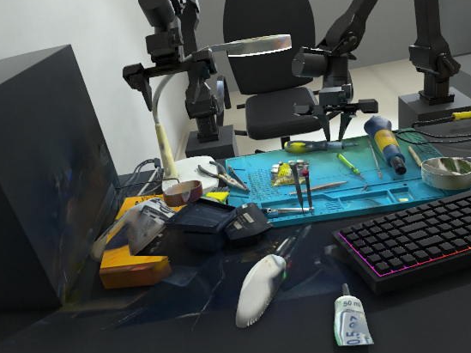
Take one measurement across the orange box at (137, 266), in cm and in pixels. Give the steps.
Actual size ≈ 13.0 cm
Opposite edges: (102, 258), (169, 274)
Size in the image = sqrt((169 - 102)^2 + (274 - 258)^2) = 69 px
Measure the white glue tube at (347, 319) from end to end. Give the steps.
Actual size ≈ 6.7 cm
Opposite edges: (341, 297), (356, 345)
Size in the image = sqrt((356 - 341)^2 + (345 - 297)^2) = 50 px
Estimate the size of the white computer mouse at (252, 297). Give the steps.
Actual size ≈ 12.9 cm
Opposite edges: (237, 326), (276, 256)
Size in the image = sqrt((276 - 237)^2 + (326 - 256)^2) = 80 px
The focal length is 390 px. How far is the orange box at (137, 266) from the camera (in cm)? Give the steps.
Depth = focal length * actual size / size in the image = 390 * 13.0 / 69 = 73.5 cm
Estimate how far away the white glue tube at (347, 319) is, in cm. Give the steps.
Depth = focal length * actual size / size in the image = 390 * 6.7 / 50 = 52.3 cm
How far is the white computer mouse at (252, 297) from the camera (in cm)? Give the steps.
Depth = focal length * actual size / size in the image = 390 * 12.9 / 80 = 62.9 cm
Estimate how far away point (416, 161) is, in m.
0.802
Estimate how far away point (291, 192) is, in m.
0.814
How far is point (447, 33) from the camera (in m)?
1.843
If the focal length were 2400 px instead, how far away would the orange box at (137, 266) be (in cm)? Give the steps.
Depth = focal length * actual size / size in the image = 2400 * 13.0 / 69 = 452.2 cm
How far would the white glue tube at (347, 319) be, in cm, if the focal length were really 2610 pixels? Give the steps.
Depth = focal length * actual size / size in the image = 2610 * 6.7 / 50 = 349.7 cm
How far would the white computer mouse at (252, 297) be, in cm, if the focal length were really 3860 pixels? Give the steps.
Depth = focal length * actual size / size in the image = 3860 * 12.9 / 80 = 622.4 cm
